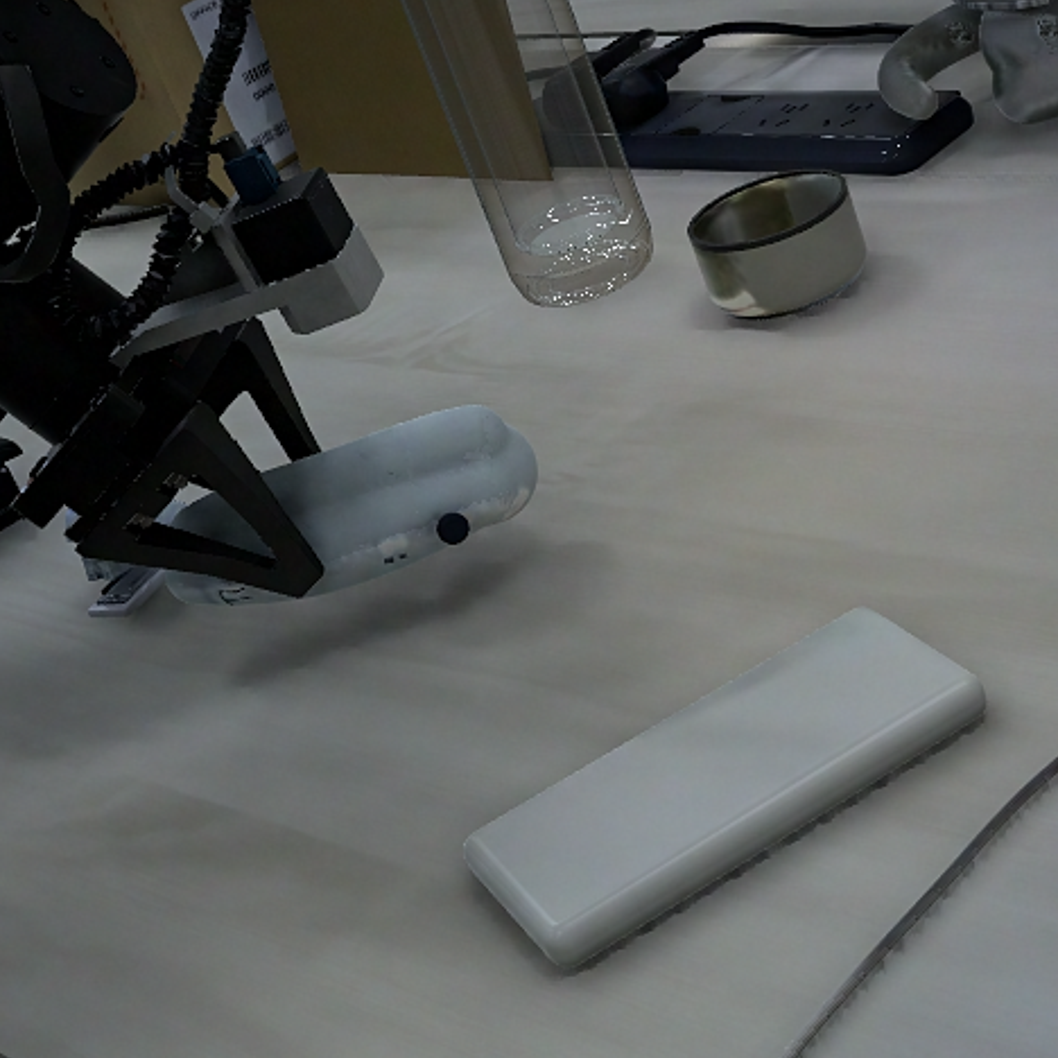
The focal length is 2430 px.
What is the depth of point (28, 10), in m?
0.798
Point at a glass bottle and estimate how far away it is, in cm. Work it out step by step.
Location: (500, 57)
Edge pixels: (441, 99), (584, 43)
Size in the image = sqrt((584 - 441)**2 + (99 - 43)**2) = 154 px
Actual size ~ 6.7 cm
Depth = focal length * actual size / size in the image = 2430 * 6.7 / 154 = 105.7 cm
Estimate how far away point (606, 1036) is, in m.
0.646
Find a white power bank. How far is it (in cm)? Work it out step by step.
Location: (586, 866)
Edge pixels: (507, 910), (930, 648)
Size in the image = sqrt((930 - 507)**2 + (910 - 648)**2) = 498 px
Actual size ~ 14.8 cm
Depth = focal length * actual size / size in the image = 2430 * 14.8 / 498 = 72.2 cm
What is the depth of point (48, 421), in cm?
84.0
